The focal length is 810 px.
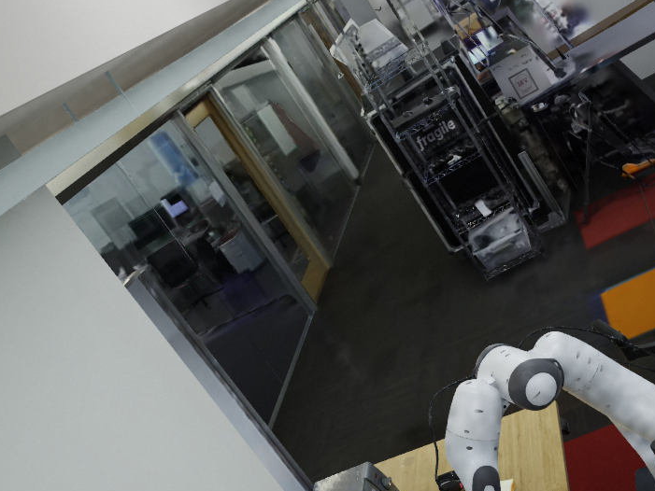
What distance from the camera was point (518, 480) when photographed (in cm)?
240.0

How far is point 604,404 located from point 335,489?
37.52 inches

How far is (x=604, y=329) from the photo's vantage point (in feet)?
7.70

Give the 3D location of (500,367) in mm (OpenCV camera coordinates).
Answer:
(357, 253, 1692)

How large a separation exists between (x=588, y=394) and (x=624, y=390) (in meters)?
0.08

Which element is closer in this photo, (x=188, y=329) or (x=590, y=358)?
(x=590, y=358)

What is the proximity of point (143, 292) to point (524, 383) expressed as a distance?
1.45 metres

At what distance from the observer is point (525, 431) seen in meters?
2.58

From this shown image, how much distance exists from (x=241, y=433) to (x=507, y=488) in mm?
924

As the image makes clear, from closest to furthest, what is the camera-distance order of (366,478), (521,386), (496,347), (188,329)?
(521,386) → (496,347) → (366,478) → (188,329)

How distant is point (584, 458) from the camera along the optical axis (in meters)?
3.56

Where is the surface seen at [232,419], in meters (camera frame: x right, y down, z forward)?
(-0.329, 0.601, 2.753)

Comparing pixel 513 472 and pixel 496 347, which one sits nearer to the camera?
pixel 496 347

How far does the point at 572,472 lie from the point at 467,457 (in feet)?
6.87

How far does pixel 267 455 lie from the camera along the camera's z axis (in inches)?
111.69

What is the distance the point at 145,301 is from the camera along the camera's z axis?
8.687 ft

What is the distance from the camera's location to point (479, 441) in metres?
1.66

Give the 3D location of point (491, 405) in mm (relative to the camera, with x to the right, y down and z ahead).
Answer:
(335, 329, 1666)

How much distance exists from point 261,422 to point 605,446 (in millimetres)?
1612

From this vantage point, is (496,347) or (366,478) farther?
(366,478)

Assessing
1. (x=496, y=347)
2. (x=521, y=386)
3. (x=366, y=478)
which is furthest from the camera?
(x=366, y=478)

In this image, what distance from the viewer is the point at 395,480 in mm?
2735

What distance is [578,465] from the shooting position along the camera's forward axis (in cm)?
354.6
